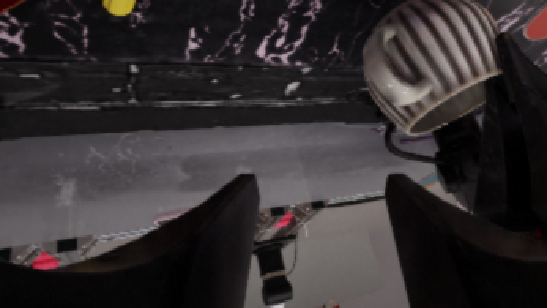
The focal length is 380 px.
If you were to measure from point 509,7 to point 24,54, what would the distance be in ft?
1.489

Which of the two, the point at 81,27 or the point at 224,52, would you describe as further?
the point at 224,52

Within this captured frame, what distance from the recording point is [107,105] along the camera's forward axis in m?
0.404

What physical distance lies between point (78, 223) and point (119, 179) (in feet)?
0.599

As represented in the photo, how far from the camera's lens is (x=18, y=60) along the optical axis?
329mm

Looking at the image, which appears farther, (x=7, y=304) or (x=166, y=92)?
(x=166, y=92)

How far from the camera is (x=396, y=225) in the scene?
0.133 metres

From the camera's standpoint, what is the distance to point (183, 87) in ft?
1.324

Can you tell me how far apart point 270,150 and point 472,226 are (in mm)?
507

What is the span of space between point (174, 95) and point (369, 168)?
19.04 inches

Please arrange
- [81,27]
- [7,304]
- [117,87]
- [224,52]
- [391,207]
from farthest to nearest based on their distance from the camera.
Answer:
[117,87]
[224,52]
[81,27]
[391,207]
[7,304]

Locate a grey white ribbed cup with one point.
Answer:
[445,68]

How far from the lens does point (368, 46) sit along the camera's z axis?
0.767 ft

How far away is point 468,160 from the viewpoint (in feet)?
1.442

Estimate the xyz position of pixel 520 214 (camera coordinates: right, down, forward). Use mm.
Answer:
(149, 36, 217)

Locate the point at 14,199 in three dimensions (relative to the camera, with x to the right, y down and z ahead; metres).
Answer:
(-0.332, 0.056, 0.558)

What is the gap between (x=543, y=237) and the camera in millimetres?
210

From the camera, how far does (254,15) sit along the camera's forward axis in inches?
12.63
